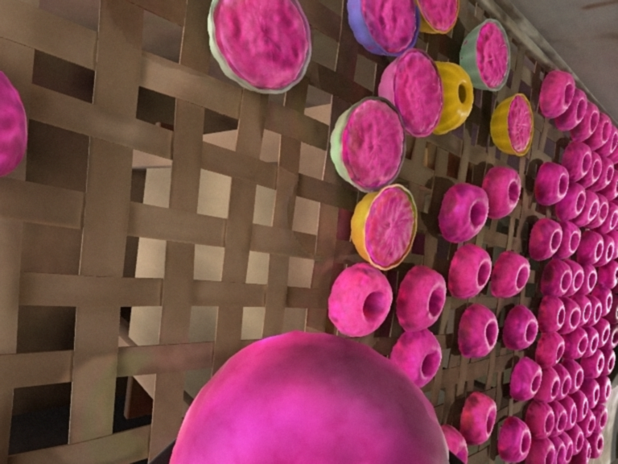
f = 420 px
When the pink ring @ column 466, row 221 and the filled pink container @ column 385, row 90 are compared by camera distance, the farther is the pink ring.
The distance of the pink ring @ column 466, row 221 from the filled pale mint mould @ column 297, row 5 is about 24 cm.
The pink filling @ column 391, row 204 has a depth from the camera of 31 cm.
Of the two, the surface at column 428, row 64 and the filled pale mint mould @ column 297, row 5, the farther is the surface at column 428, row 64.
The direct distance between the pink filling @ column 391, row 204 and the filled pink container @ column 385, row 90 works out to 8 cm.
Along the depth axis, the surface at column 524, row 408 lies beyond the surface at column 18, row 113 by 44 cm.
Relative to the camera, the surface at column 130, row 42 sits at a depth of 22 cm.
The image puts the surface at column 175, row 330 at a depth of 25 cm.
